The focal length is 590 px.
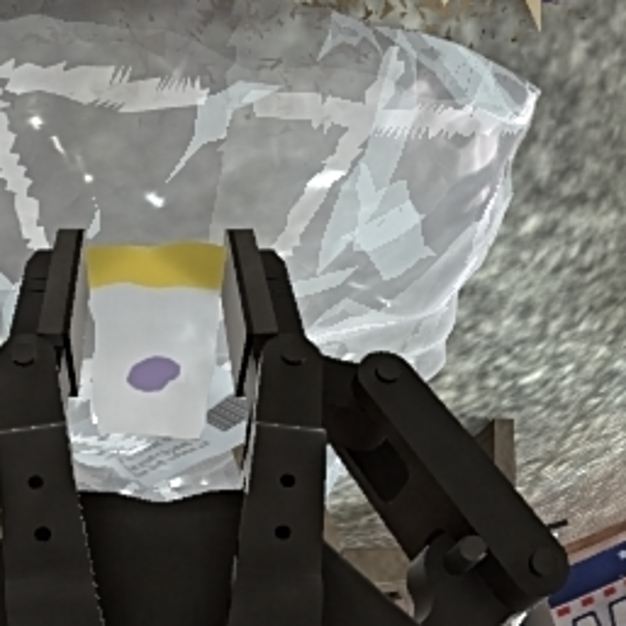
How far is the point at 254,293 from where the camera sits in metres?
0.127

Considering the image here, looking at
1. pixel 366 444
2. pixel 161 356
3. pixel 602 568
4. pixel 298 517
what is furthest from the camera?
pixel 602 568

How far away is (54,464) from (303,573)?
0.041 m

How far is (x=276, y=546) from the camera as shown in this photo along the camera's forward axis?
0.270 feet

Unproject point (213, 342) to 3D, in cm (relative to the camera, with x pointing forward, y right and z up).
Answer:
(16.9, -2.9, -0.9)

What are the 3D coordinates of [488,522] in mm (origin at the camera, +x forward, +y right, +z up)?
(96, 31, -37)

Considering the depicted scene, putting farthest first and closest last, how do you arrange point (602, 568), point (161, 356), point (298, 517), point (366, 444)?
point (602, 568) > point (161, 356) > point (366, 444) > point (298, 517)

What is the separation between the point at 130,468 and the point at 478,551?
0.243 m

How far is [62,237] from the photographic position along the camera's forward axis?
0.128 meters

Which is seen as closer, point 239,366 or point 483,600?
point 483,600

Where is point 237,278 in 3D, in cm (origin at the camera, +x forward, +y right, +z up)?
(12.9, -1.7, 0.8)

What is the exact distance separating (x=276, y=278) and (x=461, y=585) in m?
0.079

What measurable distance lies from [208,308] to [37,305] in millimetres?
52

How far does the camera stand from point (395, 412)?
110 millimetres

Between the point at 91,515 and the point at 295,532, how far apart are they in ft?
0.103

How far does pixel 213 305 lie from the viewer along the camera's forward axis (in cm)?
15.9

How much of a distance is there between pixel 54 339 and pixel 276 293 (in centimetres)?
5.0

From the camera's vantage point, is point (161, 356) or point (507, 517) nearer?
point (507, 517)

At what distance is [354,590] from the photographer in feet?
0.281

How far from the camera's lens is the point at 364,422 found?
0.118m

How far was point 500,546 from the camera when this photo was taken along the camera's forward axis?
0.305 ft

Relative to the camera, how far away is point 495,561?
0.092 m

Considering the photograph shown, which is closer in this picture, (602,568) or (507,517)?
(507,517)
